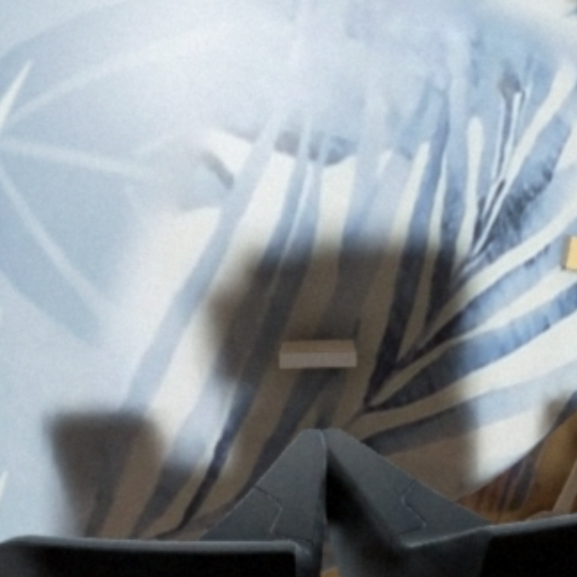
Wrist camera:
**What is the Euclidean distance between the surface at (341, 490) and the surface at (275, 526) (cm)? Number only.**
2.5

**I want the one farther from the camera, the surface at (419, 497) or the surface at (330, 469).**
surface at (330, 469)

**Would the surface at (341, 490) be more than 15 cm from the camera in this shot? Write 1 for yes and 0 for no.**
0

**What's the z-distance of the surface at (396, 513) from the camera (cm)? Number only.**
5.7

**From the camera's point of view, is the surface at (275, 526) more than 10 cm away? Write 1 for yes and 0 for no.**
0

